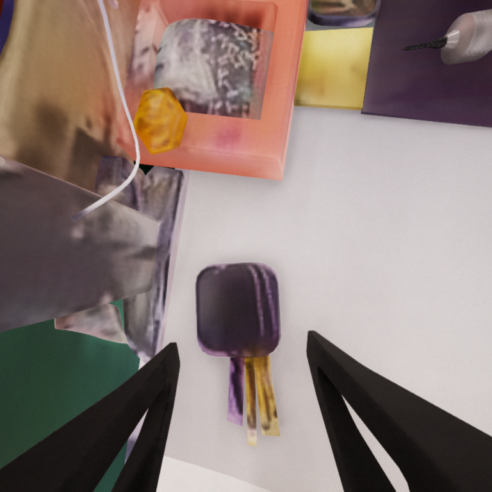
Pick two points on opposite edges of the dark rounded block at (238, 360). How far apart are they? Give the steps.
Real size ~ 8.5 cm
Edges: (237, 262), (240, 425)
Apparent size = sqrt((240 - 237)**2 + (425 - 262)**2) = 163 px
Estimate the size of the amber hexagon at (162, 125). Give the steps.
Real size ~ 3.1 cm
Edges: (143, 92), (176, 148)
Apparent size = sqrt((176 - 143)**2 + (148 - 92)**2) = 65 px
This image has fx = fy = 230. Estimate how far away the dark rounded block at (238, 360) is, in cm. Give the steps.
Distance = focal length * real size / apparent size = 230 * 8.5 / 163 = 12.0 cm
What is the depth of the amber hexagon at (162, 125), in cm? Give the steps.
Distance = focal length * real size / apparent size = 230 * 3.1 / 65 = 11.0 cm
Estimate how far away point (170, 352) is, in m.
0.095
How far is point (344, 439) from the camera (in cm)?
7.7
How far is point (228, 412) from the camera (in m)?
0.120
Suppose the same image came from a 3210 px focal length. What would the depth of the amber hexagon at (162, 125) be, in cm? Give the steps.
Distance = focal length * real size / apparent size = 3210 * 3.1 / 65 = 153.1 cm
